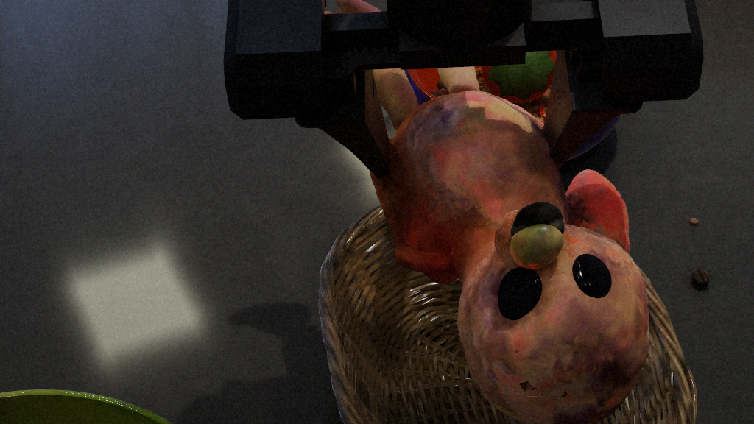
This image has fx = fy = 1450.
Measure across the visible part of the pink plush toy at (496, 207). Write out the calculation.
Real size ≈ 15.7 cm
Edges: (427, 101), (622, 403)
Apparent size = sqrt((622 - 427)^2 + (403 - 101)^2) = 359 px
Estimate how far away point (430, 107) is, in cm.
63.6
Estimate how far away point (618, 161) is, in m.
0.865
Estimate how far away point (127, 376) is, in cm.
73.0
